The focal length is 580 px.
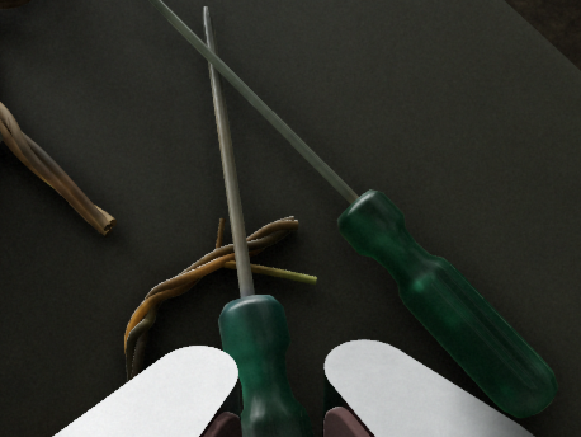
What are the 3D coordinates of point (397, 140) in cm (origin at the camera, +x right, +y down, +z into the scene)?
(4.1, -3.0, 23.0)

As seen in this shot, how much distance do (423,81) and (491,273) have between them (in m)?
0.08

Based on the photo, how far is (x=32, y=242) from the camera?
204 millimetres

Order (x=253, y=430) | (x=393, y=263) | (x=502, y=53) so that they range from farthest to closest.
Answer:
1. (x=502, y=53)
2. (x=393, y=263)
3. (x=253, y=430)

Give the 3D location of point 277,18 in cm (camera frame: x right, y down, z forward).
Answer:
(-0.6, -8.6, 25.2)

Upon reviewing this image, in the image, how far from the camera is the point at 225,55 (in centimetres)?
24.3

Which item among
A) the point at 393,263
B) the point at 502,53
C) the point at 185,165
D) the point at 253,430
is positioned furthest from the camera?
the point at 502,53

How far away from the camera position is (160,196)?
0.704 ft

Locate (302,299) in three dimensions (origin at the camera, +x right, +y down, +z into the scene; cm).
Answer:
(0.4, 2.8, 20.1)

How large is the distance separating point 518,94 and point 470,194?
52 mm

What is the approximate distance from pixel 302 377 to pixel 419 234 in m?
0.07

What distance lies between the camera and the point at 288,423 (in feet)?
0.49

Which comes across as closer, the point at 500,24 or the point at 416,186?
the point at 416,186

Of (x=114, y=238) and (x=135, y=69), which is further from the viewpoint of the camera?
(x=135, y=69)

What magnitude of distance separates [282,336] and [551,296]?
0.335 feet

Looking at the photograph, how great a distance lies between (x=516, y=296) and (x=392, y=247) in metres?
0.05

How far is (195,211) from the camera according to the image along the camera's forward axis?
213mm

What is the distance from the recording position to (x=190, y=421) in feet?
0.40

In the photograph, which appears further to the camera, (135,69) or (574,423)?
(135,69)

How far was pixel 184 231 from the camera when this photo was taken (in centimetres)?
20.9

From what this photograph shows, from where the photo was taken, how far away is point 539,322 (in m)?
0.20

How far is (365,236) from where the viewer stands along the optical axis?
0.611 feet

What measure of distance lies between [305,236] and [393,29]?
103 millimetres
